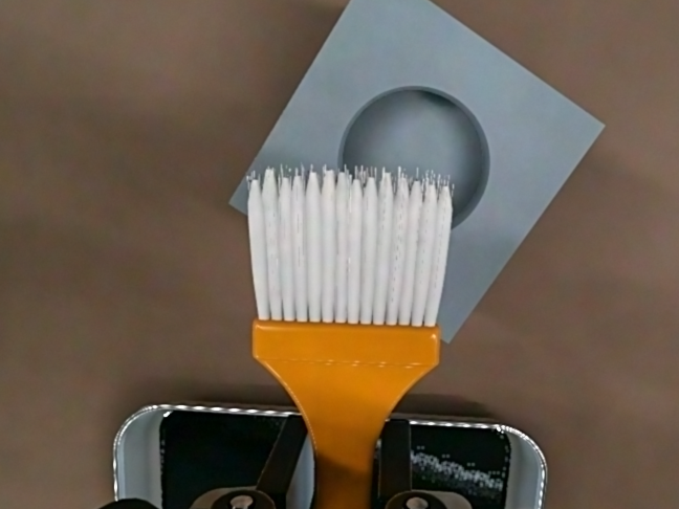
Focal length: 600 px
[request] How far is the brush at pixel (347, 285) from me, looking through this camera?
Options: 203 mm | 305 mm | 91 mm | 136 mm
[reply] 136 mm
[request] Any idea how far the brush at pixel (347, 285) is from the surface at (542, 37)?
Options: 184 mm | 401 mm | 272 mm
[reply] 184 mm
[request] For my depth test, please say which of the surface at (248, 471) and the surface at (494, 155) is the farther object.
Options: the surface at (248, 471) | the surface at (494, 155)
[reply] the surface at (248, 471)
